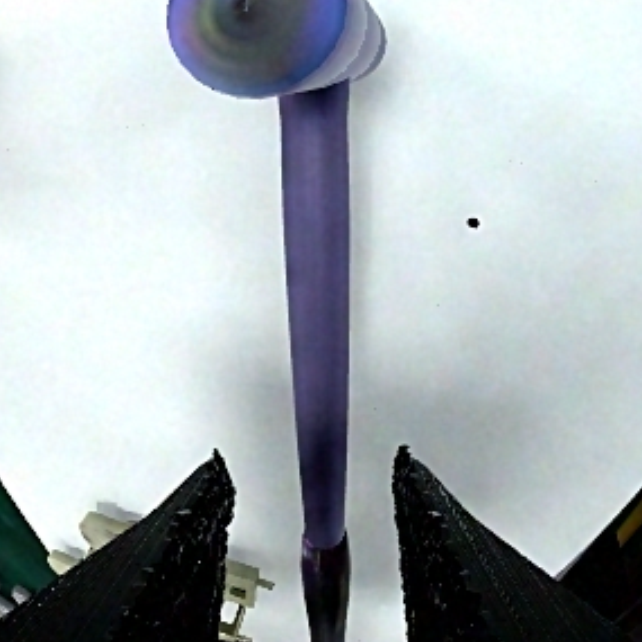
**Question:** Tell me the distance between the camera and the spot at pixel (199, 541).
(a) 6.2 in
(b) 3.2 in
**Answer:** (b) 3.2 in

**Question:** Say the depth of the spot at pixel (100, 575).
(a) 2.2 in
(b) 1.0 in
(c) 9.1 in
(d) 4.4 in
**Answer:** (a) 2.2 in

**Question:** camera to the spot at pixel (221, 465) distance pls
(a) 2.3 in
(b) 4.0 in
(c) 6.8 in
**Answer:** (b) 4.0 in

